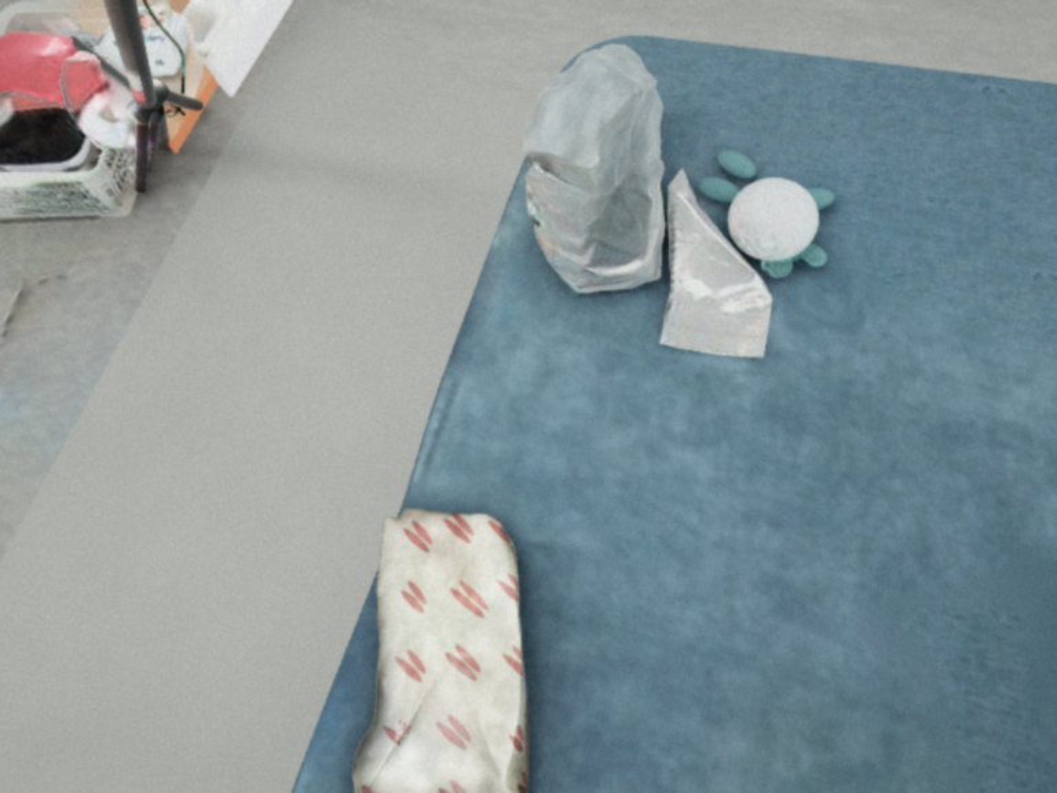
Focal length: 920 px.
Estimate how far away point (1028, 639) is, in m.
0.491
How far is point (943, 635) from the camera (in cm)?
49.7
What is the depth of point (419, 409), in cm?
143.6
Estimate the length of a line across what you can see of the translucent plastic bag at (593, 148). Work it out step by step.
Actual size ~ 14.7 cm
Opposite edges: (591, 51), (596, 291)
Apparent size = sqrt((596 - 591)**2 + (291 - 51)**2) = 240 px
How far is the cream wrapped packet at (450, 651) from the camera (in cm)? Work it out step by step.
Actual size ~ 7.8 cm
Opposite edges: (378, 651), (522, 651)
Apparent size = 522 - 378 = 144 px
Distance from the camera = focal length * actual size / apparent size = 920 * 7.8 / 144 = 49.8 cm
